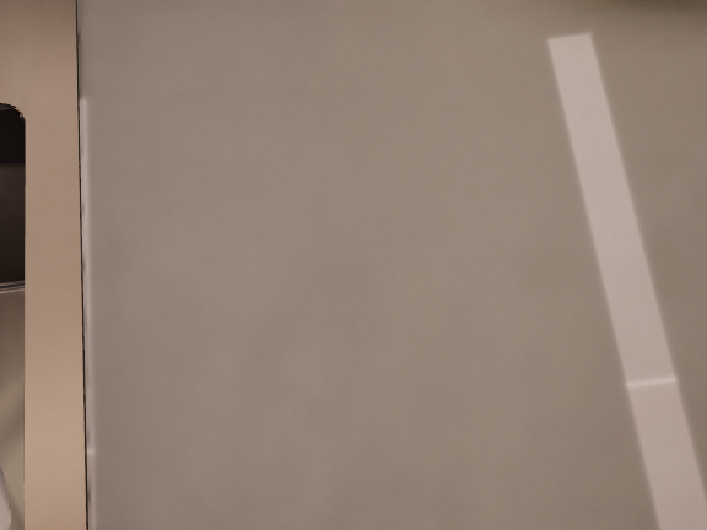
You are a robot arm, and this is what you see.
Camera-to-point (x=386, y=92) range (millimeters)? 332
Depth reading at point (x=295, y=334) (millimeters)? 302
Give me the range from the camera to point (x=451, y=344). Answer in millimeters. 299
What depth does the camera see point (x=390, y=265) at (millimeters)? 309
